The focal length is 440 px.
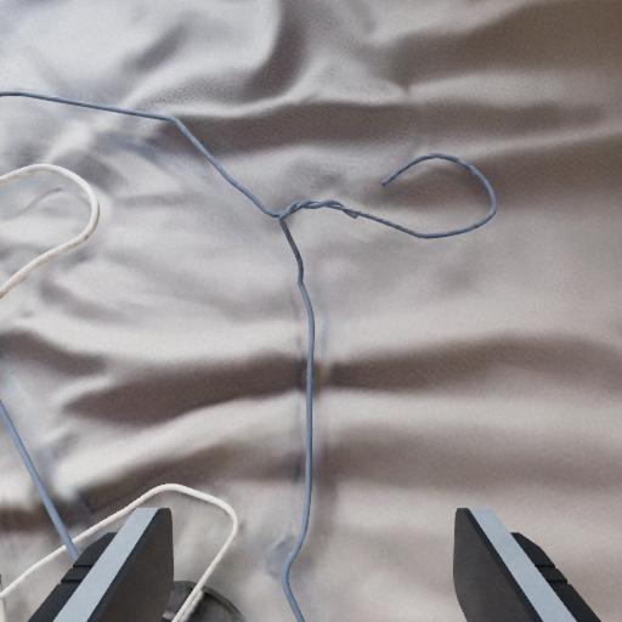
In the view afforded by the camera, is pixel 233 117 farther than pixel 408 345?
Yes

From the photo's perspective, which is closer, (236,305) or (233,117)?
(236,305)

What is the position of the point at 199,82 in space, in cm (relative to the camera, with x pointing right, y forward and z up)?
(-5.7, 22.6, 11.7)

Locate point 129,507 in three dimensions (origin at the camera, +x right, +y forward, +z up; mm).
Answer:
(-67, 165, -73)

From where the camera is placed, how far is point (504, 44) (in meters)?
0.23

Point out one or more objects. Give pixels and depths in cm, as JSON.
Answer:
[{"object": "thin white wire hanger", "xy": [139, 501], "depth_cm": 16.6}, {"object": "white wire hangers", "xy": [13, 176], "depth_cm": 20.2}, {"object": "bent wire", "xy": [481, 177], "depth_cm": 21.0}]

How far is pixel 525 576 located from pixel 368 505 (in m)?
0.11

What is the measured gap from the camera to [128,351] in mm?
191

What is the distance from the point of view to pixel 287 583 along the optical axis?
6.31 inches

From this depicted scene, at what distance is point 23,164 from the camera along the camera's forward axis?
219mm

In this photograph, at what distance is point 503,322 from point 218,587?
0.16 meters

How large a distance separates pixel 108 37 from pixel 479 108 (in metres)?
0.20

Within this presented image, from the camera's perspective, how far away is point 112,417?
0.605 ft

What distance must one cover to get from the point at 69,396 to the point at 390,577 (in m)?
0.15

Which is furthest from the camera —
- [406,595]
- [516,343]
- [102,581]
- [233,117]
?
[233,117]

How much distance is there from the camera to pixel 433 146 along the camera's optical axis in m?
0.22

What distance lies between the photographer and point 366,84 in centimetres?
22.3

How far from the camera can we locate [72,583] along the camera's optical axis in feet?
0.27
